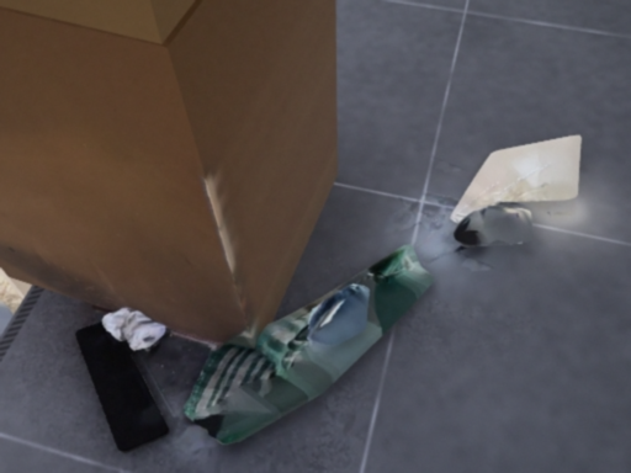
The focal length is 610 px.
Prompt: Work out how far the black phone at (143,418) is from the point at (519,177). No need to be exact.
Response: 50 cm

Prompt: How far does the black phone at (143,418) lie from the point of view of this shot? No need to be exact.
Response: 59 cm

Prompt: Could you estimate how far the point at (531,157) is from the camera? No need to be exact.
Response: 74 cm

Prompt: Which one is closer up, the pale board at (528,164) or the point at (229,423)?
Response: the point at (229,423)

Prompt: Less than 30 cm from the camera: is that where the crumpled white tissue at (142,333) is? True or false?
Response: false

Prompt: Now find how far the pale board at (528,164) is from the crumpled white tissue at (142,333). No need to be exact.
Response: 49 cm

